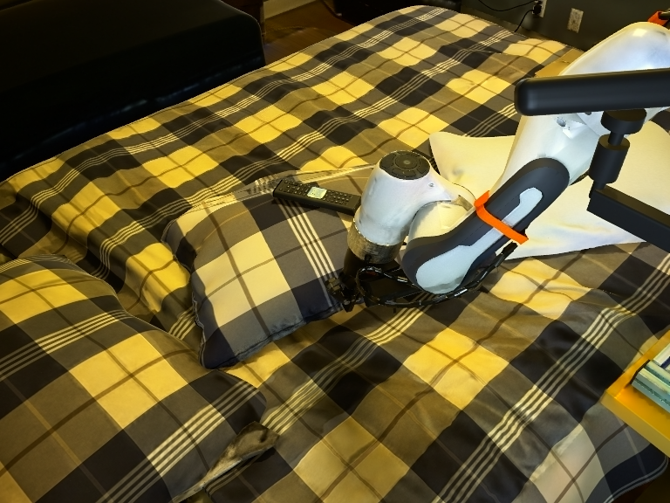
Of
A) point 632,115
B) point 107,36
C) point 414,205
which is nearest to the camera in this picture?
point 632,115

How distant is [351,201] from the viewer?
1.185m

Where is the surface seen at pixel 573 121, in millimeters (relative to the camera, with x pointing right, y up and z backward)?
(274, 149, -659)

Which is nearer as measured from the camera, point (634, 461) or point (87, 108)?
point (634, 461)

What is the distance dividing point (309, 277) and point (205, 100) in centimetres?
97.6

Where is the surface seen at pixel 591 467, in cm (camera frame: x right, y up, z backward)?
(47.7, -40.2, -106.8)

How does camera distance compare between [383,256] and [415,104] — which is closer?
[383,256]

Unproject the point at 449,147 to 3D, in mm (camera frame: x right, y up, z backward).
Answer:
(309, 280, -1542)

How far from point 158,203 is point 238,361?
52.6cm

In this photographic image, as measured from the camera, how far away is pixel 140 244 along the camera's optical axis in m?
1.322

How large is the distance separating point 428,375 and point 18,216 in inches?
44.00

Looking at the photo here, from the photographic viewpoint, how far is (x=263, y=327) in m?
1.109

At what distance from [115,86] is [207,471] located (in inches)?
68.43

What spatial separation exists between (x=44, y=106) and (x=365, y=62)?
1.193 meters

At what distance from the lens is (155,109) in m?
2.402

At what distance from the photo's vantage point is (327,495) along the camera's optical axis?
960 mm

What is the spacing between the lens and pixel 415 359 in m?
1.125

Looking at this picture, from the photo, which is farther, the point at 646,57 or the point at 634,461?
the point at 634,461

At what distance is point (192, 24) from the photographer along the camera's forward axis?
8.002ft

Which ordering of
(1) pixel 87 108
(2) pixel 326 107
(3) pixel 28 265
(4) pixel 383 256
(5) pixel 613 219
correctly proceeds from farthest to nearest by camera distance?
(1) pixel 87 108, (2) pixel 326 107, (3) pixel 28 265, (4) pixel 383 256, (5) pixel 613 219

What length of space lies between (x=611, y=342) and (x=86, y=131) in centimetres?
200.4

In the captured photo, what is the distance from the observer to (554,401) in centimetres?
106.8

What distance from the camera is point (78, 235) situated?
1394mm
